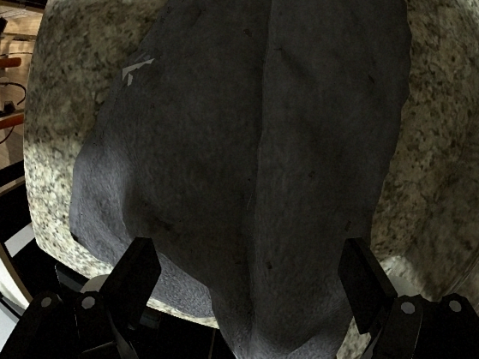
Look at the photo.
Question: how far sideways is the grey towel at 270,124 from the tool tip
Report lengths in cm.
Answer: Centering the tool tip on the grey towel at 270,124 calls for a sideways translation of 1.1 cm right.

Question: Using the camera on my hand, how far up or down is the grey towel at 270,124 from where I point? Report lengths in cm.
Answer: In end-effector coordinates, the vertical delta from the gripper's pointing axis to the grey towel at 270,124 is 5.5 cm up.

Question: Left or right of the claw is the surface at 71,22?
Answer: Compared with the jaws, the surface at 71,22 is off to the left.

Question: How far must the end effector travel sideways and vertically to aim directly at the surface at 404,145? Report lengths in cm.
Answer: Aiming the tool tip at the surface at 404,145 without moving forward requires 13.4 cm right and 3.7 cm up.

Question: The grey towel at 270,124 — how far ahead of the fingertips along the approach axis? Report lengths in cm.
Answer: Along the tool axis, the grey towel at 270,124 sits beyond the tool tip by 1.7 cm.

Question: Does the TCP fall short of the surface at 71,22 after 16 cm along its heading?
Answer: no

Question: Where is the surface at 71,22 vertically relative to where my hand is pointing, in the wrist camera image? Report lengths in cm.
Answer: The gripper's vertical error to the surface at 71,22, expressed in its own frame, is 16.5 cm up.

